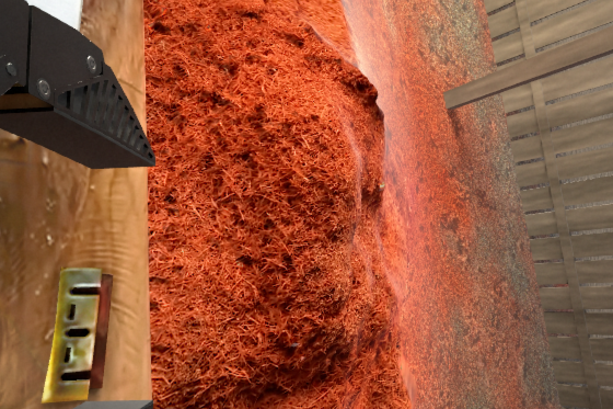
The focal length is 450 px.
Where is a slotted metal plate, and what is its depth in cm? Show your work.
Location: (84, 342)
Edge pixels: (70, 401), (90, 267)
Size in pixels = sqrt((90 - 70)^2 + (401 - 267)^2) = 135 px
Real size ≈ 8.2 cm
Distance = focal length * real size / size in pixels = 450 * 8.2 / 135 = 27.3 cm
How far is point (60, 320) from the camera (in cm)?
28.2
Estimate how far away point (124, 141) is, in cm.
16.2
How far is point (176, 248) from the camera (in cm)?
85.0
